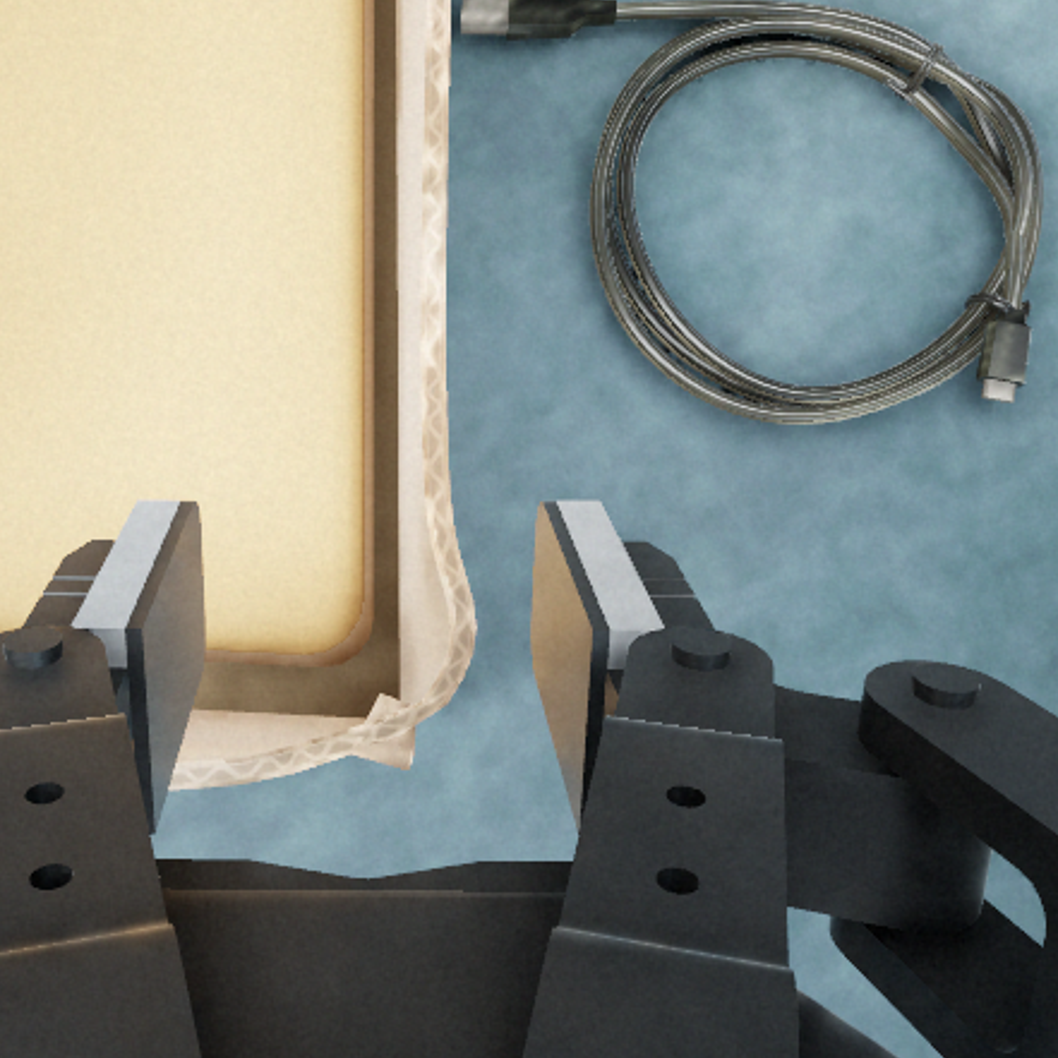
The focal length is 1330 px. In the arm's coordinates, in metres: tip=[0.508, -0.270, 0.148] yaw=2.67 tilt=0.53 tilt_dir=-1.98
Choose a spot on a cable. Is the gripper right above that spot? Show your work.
Cable: pixel (529, 3)
Spot straight below the gripper: (396, 668)
Gap right in the image ≈ 0.036 m
Gap up in the image ≈ 0.176 m
Image right, in the arm's axes = (cos(yaw), sin(yaw)) = (cos(2.67), sin(2.67)) = (-0.891, 0.454)
Image up, in the arm's axes = (-sin(yaw), cos(yaw)) = (-0.454, -0.891)
Move = gap right × image right + gap up × image up = 0.036 × (-0.891, 0.454) + 0.176 × (-0.454, -0.891) = (-0.112, -0.140) m
Goal = tip + move = (0.508, -0.270) + (-0.112, -0.140) = (0.396, -0.410) m
Distance to move = √((-0.112)² + (-0.140)²) = 0.179 m
Lined up (within 0.02 m)? 0.179 ≥ 0.02, so no
